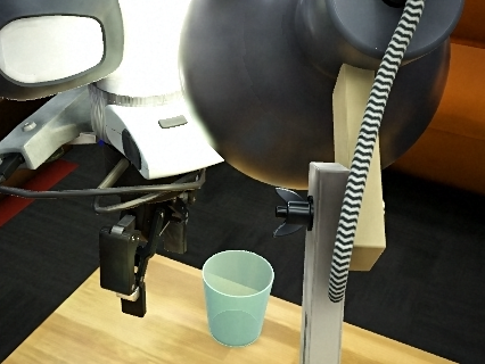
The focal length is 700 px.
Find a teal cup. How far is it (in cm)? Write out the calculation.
Location: (237, 319)
Edge pixels: (237, 250), (237, 346)
Apparent size = 346 − 250 = 96 px
Actual size ≈ 10.4 cm
Distance from the camera = focal length × actual size ÷ apparent size = 700 × 10.4 ÷ 96 = 75.8 cm
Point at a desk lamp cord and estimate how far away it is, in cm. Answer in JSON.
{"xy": [361, 173], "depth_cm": 24.3}
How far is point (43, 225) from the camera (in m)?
2.136
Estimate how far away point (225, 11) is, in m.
0.341
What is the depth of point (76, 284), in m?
1.914
